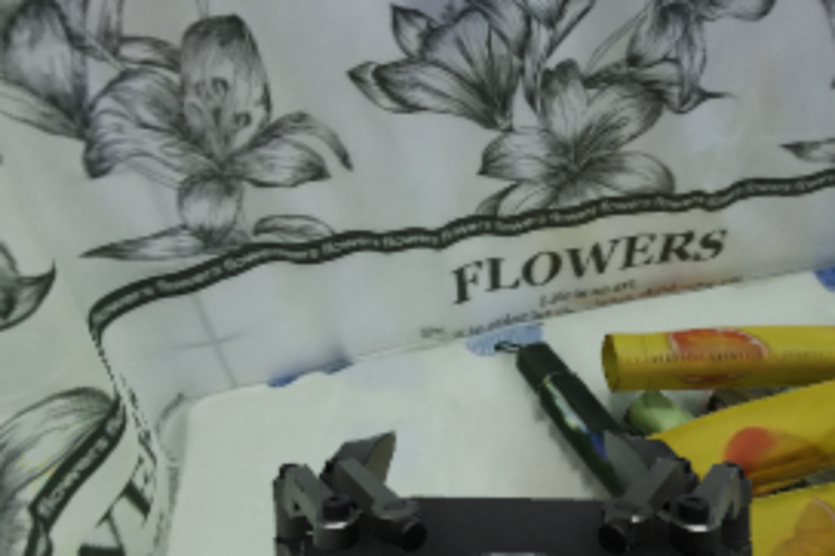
Question: How should I move — left/right, up/down — so the gripper aims at the spot at 164,437?
Answer: 297 mm left, then 85 mm down

Question: how much left or right till im lined up with the yellow umbrella sleeve at 664,367
Answer: 134 mm right

Question: how far till the fingertips are even with the yellow umbrella sleeve at 664,367
Answer: about 192 mm

Question: If the hand keeps moving straight where it points, how far until the fingertips are level with the spot at 354,428?
Answer: about 246 mm

Question: The spot at 793,367: still ahead of the fingertips after they advance 90 mm in the direction they face? Write 1 for yes and 0 for no.
Answer: 1

